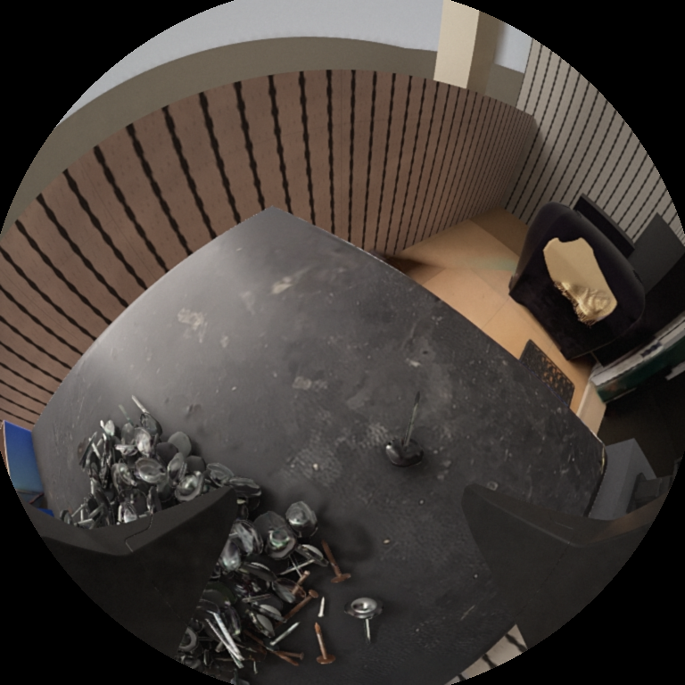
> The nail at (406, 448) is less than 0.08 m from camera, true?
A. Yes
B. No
B. No
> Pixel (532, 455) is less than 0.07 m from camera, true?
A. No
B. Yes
A. No
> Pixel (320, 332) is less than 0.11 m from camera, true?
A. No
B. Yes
A. No
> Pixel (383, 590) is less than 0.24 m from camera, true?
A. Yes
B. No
A. Yes
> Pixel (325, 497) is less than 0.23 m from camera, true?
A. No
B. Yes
B. Yes
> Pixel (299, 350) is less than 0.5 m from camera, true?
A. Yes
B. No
A. Yes
